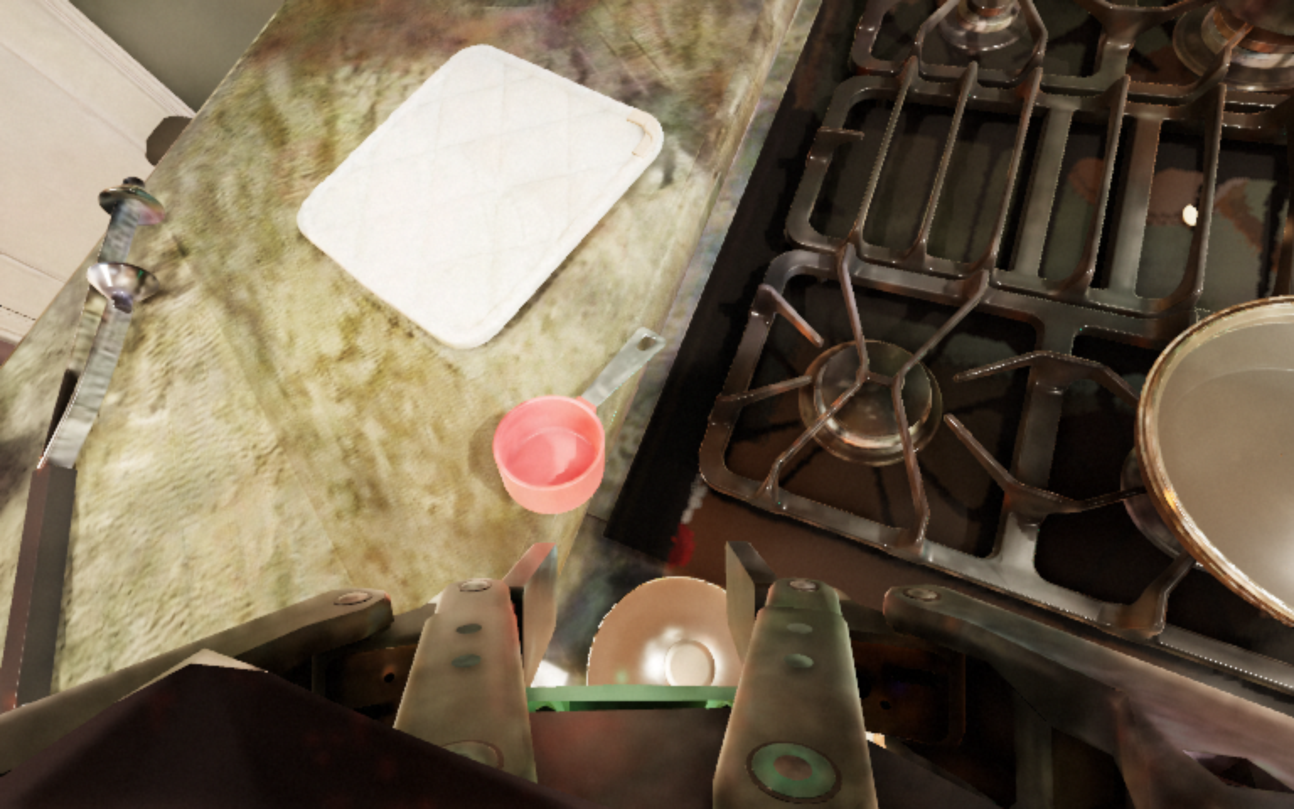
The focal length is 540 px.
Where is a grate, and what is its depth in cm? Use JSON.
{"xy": [1020, 541], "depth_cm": 36.1}
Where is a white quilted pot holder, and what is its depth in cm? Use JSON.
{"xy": [489, 236], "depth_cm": 34.7}
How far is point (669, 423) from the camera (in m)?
0.468
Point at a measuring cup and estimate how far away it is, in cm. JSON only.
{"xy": [563, 444], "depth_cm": 29.0}
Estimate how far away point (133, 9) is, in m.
1.075
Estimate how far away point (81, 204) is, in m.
1.258
